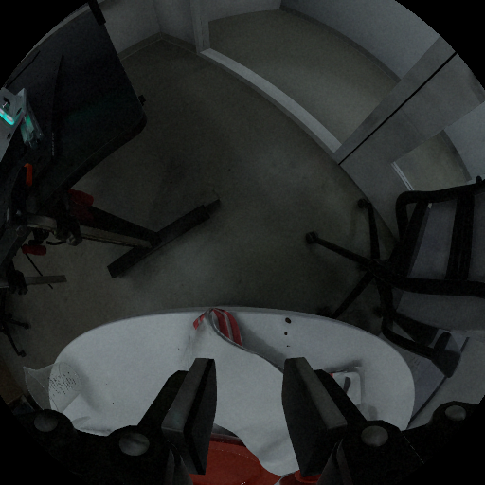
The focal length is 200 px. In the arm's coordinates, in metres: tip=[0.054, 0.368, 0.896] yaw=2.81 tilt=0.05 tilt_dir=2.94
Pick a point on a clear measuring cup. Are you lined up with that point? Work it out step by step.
Clear measuring cup: at (66, 380)
Spot straight below the gripper: (233, 269)
Offset right in the picture ≈ -0.276 m
Offset up in the picture ≈ -0.160 m
Picture right, in the arm's axes = (cos(yaw), sin(yaw)) = (cos(2.81), sin(2.81)) = (-0.946, 0.326)
Picture up, in the arm's axes = (-sin(yaw), cos(yaw)) = (-0.326, -0.946)
Move = offset right × picture right + offset up × picture up = -0.276 × (-0.946, 0.326) + (-0.160) × (-0.326, -0.946) = (0.313, 0.061) m
New position = tip + move = (0.054, 0.368) + (0.313, 0.061) = (0.367, 0.429) m
Length of the move = √(0.313² + 0.061²) = 0.319 m
Lined up (within 0.02 m)? 0.319 ≥ 0.02, so no
